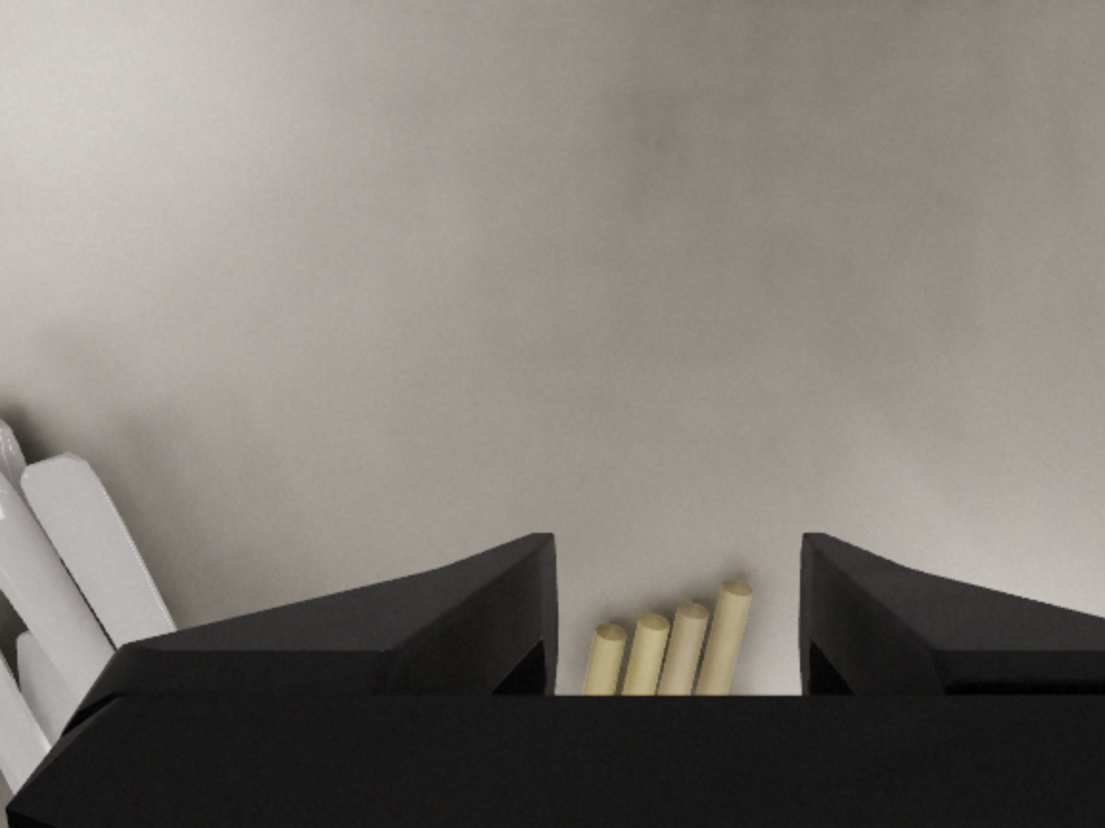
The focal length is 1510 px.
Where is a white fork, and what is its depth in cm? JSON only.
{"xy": [68, 639], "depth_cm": 23.9}
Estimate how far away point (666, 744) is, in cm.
8.8
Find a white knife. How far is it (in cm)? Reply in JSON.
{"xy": [117, 598], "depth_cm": 23.1}
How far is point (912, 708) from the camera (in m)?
0.090
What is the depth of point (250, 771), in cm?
8.6
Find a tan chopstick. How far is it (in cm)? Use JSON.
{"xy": [687, 644], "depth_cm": 25.0}
